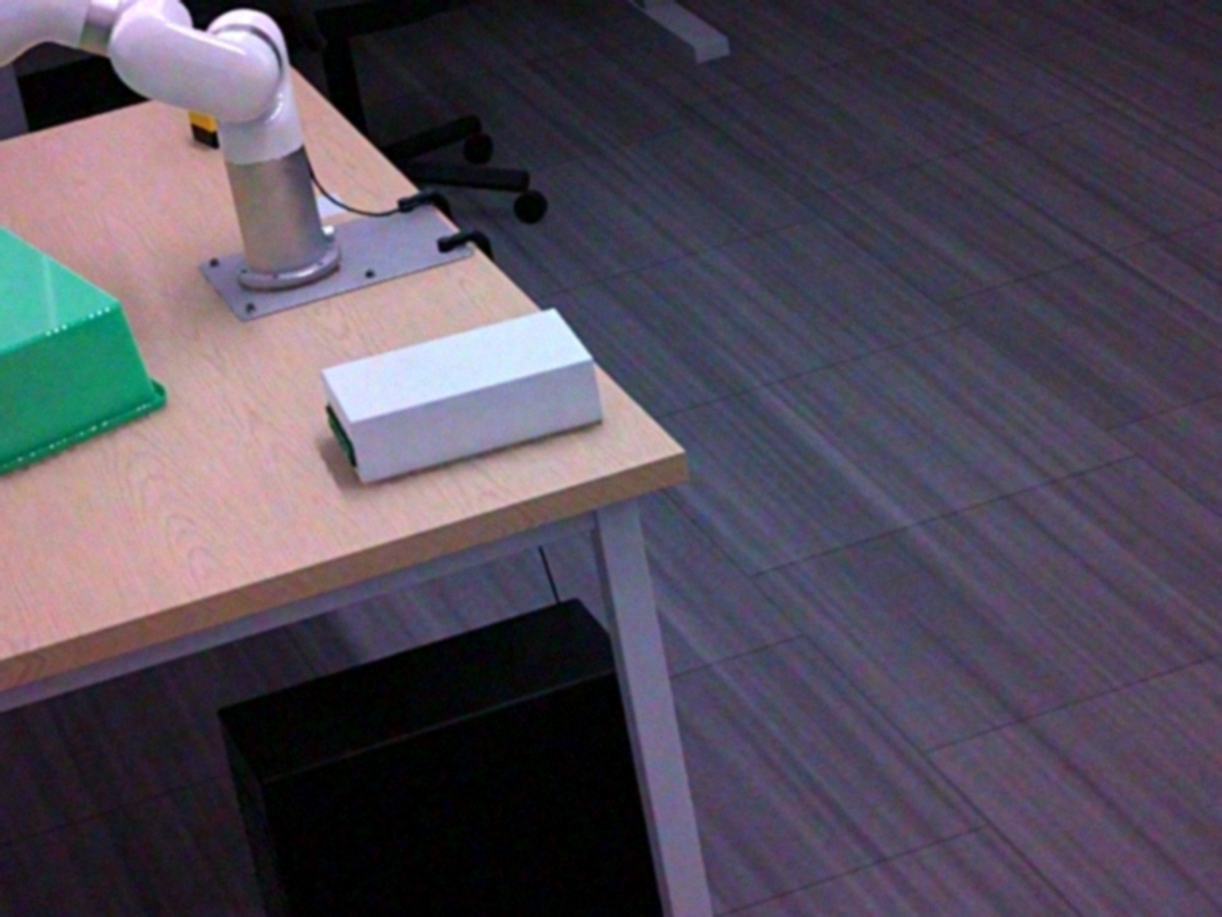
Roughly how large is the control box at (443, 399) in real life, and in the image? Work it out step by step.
Actual size ~ 28.5 cm
Edge pixels: (332, 429), (593, 359)
Size in the image = sqrt((593 - 332)**2 + (429 - 359)**2) = 270 px
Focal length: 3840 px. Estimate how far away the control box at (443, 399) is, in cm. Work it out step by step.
Distance from the camera = focal length * actual size / size in the image = 3840 * 28.5 / 270 = 405.3 cm
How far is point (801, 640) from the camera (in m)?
5.104
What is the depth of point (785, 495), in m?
5.521
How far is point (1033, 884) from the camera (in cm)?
444.9
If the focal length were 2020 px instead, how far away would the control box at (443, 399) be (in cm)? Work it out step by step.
Distance from the camera = focal length * actual size / size in the image = 2020 * 28.5 / 270 = 213.2 cm
